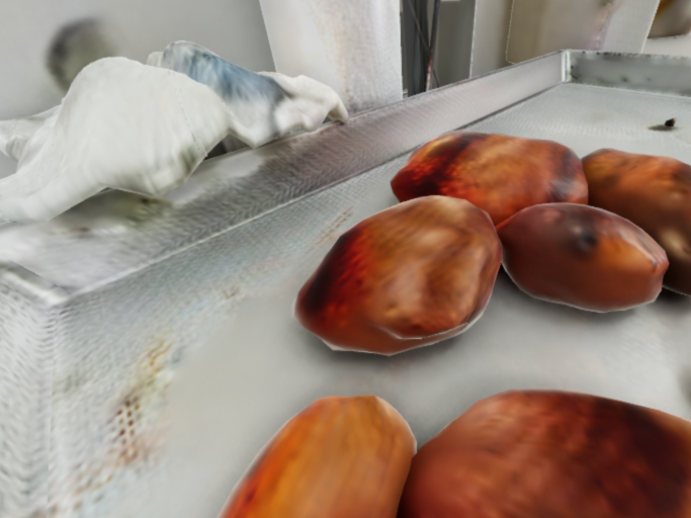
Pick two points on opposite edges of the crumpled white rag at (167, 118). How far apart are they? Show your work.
True size ≈ 12.9 cm
Endpoints: (8, 155), (322, 83)
Size in pixels = sqrt((322 - 8)^2 + (155 - 83)^2) = 322 px
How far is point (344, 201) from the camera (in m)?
0.143
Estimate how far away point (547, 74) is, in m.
0.256
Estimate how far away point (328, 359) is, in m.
0.081
